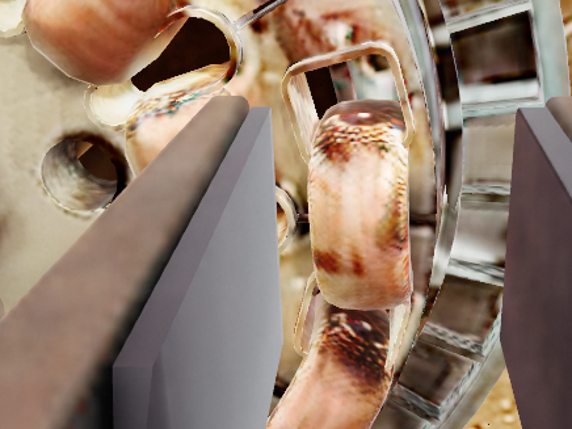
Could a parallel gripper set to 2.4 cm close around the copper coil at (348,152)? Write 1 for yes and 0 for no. 1
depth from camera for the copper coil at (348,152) It's roughly 10.7 cm from the lens.
